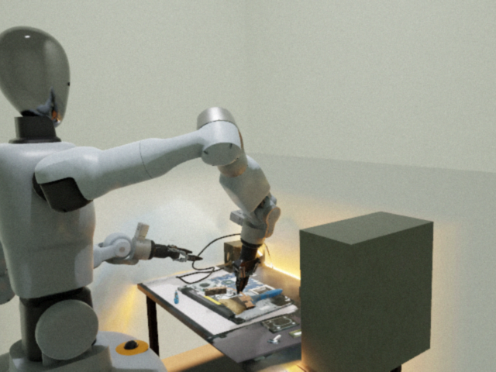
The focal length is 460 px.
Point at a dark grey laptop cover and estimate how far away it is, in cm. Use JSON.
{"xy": [242, 343], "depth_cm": 123.0}
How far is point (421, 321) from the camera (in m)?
1.155
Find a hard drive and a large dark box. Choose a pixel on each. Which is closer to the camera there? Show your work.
Hard drive: at (280, 322), depth ≈ 133.9 cm
Large dark box: at (340, 324), depth ≈ 101.2 cm
Comparison: 101.2 < 133.9
Closer: large dark box
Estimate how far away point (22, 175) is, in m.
1.039
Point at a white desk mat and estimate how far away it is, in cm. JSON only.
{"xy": [191, 309], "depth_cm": 147.2}
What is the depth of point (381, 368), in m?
1.070
